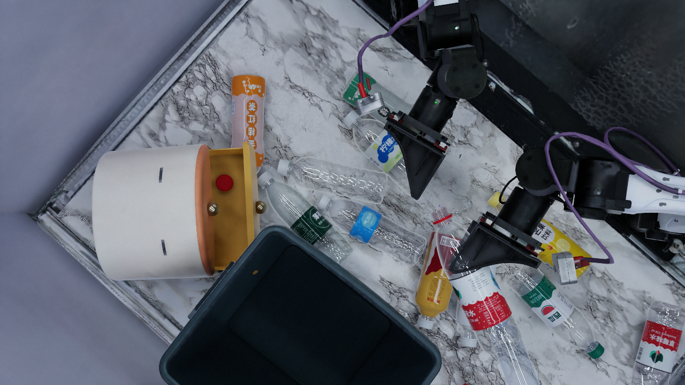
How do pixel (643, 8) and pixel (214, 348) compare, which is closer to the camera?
Pixel (214, 348).
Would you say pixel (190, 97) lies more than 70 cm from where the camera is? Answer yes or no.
Yes.
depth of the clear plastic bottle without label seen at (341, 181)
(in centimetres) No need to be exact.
Approx. 114 cm.
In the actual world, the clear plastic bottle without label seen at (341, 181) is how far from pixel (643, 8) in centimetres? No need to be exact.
Approx. 71 cm.
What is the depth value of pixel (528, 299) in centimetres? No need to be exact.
Approx. 115 cm.
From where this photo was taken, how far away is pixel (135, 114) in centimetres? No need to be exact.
Approx. 125 cm.
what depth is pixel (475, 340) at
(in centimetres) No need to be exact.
Approx. 115 cm.
